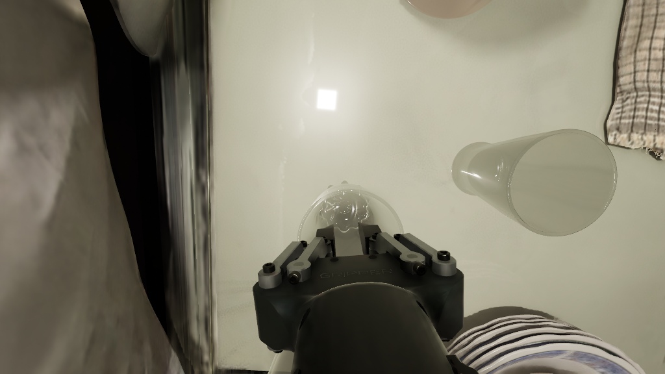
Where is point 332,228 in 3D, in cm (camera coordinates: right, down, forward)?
(0.0, 3.1, 19.9)

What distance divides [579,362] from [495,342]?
3.11 inches

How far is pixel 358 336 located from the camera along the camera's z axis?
6.7 centimetres

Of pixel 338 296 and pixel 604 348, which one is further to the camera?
pixel 604 348

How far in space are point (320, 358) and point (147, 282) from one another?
38.9 centimetres

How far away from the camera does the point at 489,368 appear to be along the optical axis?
0.235m

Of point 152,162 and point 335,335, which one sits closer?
point 335,335

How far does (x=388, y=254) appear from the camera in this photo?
0.463 feet

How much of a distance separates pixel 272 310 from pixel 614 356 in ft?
1.039

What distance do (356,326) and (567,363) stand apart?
1.034 feet

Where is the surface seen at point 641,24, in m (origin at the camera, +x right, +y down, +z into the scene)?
(0.300, -0.157, 0.260)

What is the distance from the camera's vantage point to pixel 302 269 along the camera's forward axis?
0.118 m

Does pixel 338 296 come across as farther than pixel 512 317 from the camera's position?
No

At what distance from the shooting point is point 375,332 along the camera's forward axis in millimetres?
67

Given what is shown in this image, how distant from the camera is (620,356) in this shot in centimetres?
24.1

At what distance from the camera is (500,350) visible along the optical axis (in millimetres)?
242

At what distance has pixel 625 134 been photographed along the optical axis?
27.7 centimetres

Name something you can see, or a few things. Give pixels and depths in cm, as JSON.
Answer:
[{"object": "drinking glass", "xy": [582, 166], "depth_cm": 19.8}]
